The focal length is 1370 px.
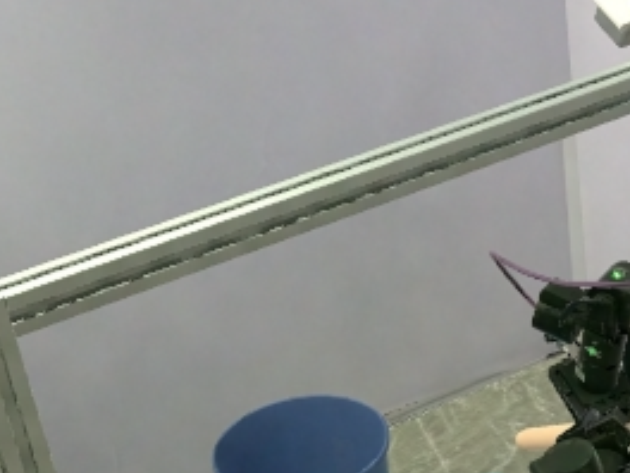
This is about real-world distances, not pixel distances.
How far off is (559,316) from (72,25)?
31.51 inches

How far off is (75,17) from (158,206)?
32.0 centimetres

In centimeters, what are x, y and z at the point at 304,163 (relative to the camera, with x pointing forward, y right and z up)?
(220.6, -1.7, 11.7)

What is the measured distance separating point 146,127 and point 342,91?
330 mm

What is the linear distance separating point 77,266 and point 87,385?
1.322 meters

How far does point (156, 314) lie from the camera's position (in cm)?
217.4

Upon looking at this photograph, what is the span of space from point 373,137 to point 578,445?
0.887m

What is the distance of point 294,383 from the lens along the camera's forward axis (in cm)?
233.5

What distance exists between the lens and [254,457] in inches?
80.75

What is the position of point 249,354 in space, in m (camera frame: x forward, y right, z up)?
(2.276, -0.109, -0.196)

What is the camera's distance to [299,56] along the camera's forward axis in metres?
2.142

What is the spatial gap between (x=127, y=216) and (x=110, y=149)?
4.35 inches

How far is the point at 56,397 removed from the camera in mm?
2141

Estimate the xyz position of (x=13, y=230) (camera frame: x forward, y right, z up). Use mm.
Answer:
(2024, -443, 9)

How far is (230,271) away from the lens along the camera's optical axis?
7.246ft

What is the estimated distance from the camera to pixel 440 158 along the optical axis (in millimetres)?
979

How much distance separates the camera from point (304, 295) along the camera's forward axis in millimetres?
2286

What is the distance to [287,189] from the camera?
945 mm
